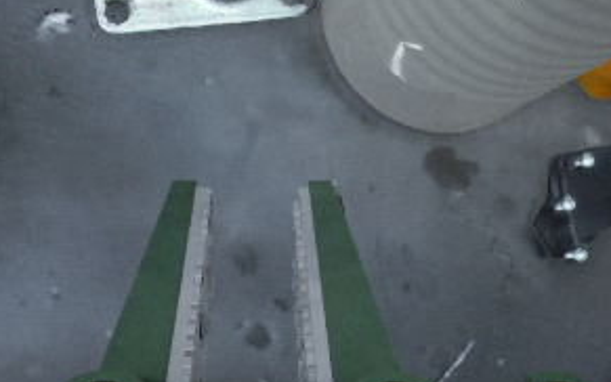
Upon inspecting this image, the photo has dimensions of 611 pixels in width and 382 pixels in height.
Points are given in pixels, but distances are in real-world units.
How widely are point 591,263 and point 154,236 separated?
0.657 feet

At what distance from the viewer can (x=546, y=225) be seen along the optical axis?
0.313 m

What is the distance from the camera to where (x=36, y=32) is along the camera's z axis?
0.283 metres

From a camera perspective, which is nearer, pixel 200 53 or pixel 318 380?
pixel 318 380

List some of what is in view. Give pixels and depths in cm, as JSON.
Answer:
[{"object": "black cover plate", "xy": [576, 177], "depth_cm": 31.8}]

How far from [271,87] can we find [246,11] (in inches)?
0.99

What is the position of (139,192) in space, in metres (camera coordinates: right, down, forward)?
(-0.050, 0.000, 0.283)

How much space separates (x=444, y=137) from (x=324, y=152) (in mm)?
42

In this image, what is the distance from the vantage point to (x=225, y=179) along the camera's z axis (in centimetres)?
29.0

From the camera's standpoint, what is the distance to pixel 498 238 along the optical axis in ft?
1.021

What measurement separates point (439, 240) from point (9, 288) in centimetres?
13.5

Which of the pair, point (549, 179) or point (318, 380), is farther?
point (549, 179)

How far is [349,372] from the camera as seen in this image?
0.407 feet

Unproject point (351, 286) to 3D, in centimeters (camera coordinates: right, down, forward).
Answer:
(0.7, 1.5, 14.5)

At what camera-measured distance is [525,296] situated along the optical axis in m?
0.310

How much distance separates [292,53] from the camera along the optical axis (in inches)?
11.95

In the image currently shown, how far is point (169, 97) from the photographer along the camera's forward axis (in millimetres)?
290

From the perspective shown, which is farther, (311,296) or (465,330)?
(465,330)
